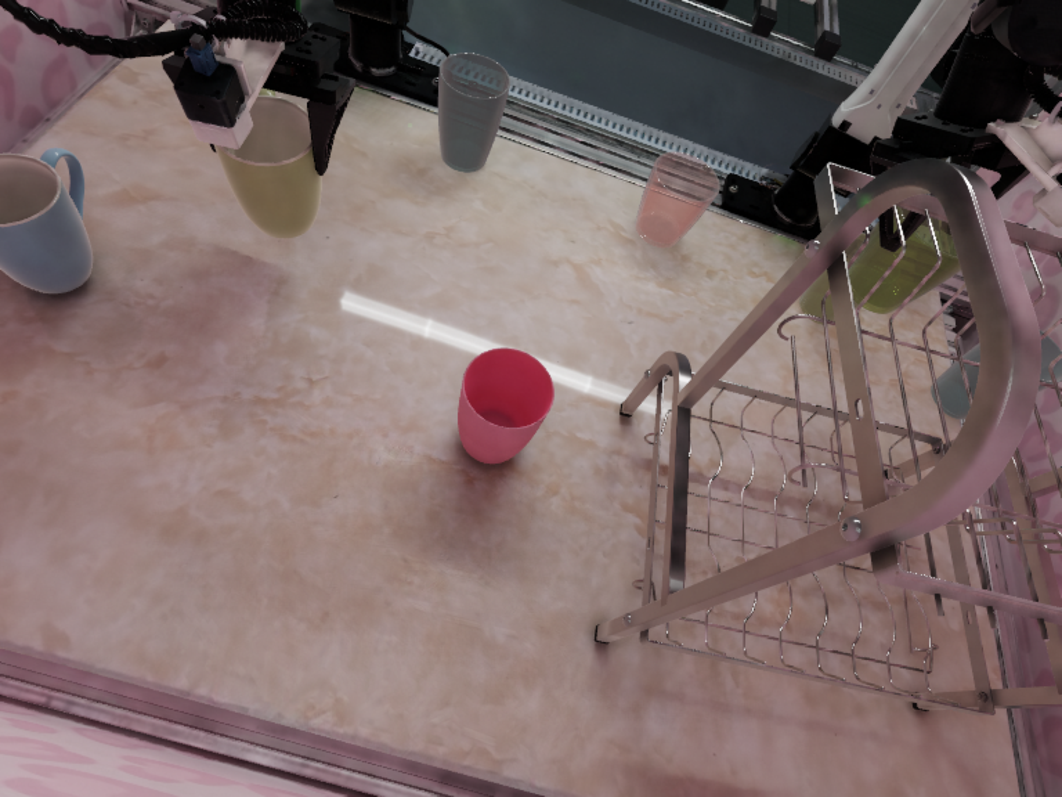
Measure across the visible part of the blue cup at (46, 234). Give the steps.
Physical size ~ 12.4 cm
Edges: (46, 149), (46, 293)
Apparent size = 293 - 149 = 144 px
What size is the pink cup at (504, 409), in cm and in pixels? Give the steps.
Physical size ~ 10.8 cm
Edges: (496, 463), (515, 349)
Apparent size = sqrt((515 - 496)**2 + (463 - 349)**2) = 116 px
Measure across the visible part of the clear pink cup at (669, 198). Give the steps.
Physical size ~ 7.6 cm
Edges: (644, 189), (703, 212)
Apparent size = sqrt((703 - 644)**2 + (212 - 189)**2) = 63 px
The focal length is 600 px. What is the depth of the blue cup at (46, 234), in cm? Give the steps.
Depth = focal length * physical size / apparent size = 600 * 12.4 / 144 = 51.7 cm
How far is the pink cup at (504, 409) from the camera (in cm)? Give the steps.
Depth = focal length * physical size / apparent size = 600 * 10.8 / 116 = 55.9 cm
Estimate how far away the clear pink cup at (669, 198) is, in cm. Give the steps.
Depth = focal length * physical size / apparent size = 600 * 7.6 / 63 = 72.4 cm
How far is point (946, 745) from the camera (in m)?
0.546
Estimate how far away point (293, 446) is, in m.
0.546
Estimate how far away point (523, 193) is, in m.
0.766
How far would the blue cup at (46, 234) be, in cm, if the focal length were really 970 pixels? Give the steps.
Depth = focal length * physical size / apparent size = 970 * 12.4 / 144 = 83.5 cm
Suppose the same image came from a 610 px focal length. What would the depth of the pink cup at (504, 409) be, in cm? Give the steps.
Depth = focal length * physical size / apparent size = 610 * 10.8 / 116 = 56.8 cm
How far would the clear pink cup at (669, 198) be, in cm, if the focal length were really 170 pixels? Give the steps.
Depth = focal length * physical size / apparent size = 170 * 7.6 / 63 = 20.5 cm
